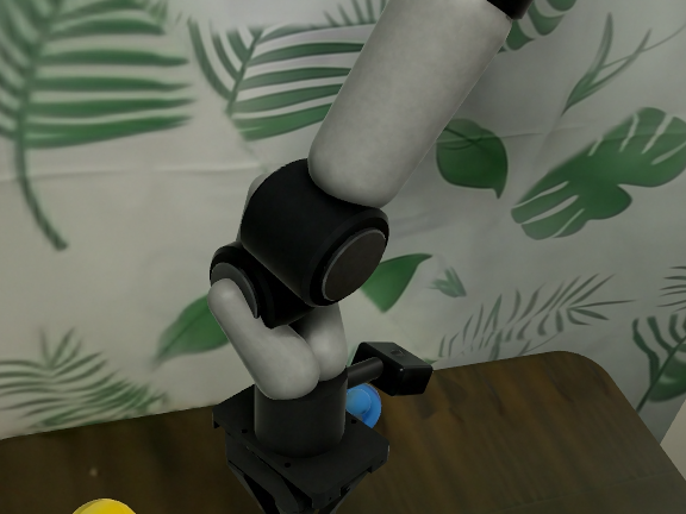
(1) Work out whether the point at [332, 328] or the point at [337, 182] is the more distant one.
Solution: point at [332, 328]
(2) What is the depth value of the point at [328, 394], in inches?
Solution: 21.0
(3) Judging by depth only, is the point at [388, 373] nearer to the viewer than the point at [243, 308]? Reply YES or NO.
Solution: NO
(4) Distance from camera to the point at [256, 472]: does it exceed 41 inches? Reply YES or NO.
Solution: NO
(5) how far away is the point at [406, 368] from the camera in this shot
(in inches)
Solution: 23.7
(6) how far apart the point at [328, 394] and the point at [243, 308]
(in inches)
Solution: 2.9
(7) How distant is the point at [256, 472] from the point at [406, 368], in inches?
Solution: 4.7
